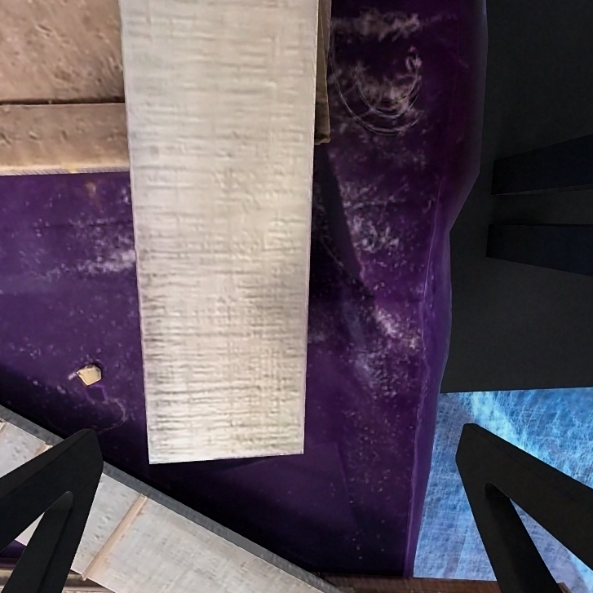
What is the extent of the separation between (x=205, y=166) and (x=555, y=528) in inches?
5.78

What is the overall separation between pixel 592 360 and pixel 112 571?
0.738 m

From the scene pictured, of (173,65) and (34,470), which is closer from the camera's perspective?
(34,470)

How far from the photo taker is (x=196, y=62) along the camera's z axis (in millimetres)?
137

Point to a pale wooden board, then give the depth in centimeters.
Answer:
(225, 174), 14.6 centimeters

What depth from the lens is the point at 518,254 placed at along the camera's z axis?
51.1cm

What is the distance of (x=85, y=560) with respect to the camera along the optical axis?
24.4 centimetres

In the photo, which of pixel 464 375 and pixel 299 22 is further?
pixel 464 375

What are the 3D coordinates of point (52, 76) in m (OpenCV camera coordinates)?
(-0.097, -0.088, 0.149)

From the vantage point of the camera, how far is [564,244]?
42.9 cm

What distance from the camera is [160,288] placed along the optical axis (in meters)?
0.155

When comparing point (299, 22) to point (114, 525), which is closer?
point (299, 22)

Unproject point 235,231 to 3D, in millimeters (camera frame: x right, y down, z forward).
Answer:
(-25, -26, 151)

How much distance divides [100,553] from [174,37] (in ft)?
0.957

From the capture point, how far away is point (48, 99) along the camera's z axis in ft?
0.495

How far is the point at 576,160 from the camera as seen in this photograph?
0.407 metres

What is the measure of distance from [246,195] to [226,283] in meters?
0.037

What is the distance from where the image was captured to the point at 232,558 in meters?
0.244
